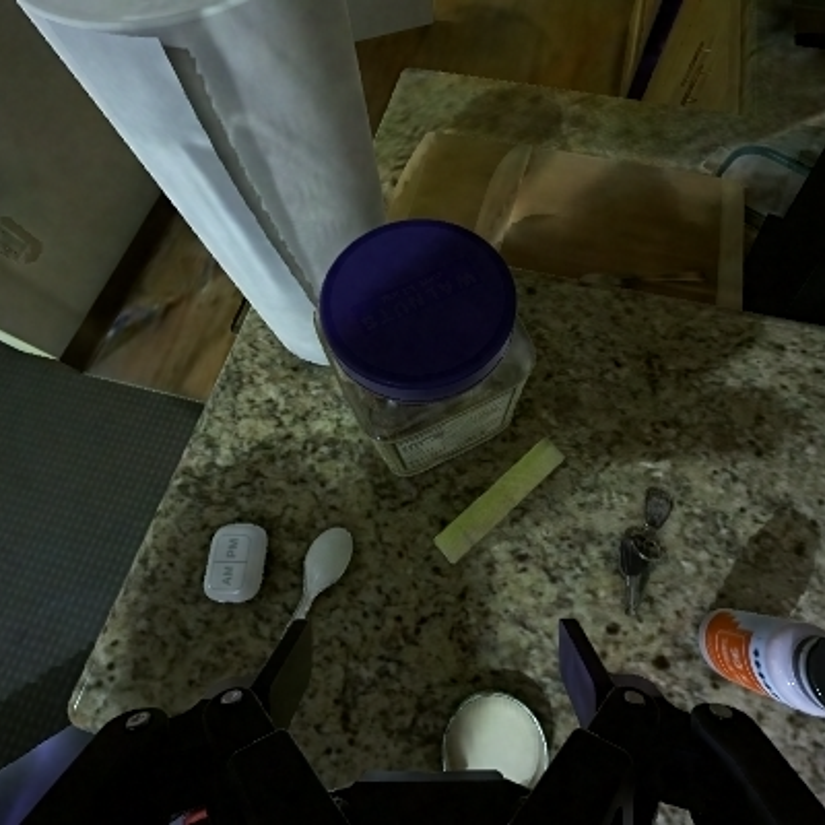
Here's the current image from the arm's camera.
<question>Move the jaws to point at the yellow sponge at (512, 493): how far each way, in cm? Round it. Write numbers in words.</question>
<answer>Right five centimetres; up two centimetres.</answer>
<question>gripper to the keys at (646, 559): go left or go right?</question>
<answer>Right.</answer>
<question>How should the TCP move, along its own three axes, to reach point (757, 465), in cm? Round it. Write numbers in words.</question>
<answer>Right twenty-nine centimetres; up three centimetres; forward twenty-one centimetres.</answer>
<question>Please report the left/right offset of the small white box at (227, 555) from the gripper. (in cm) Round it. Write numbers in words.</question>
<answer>Left seventeen centimetres.</answer>
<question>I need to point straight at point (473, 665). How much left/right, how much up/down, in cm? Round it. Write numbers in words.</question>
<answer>Right three centimetres; down twelve centimetres.</answer>
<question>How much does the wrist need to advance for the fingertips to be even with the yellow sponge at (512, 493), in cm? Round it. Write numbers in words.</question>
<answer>Fourteen centimetres.</answer>
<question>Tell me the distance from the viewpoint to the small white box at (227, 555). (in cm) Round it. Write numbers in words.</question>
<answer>Thirty-four centimetres.</answer>
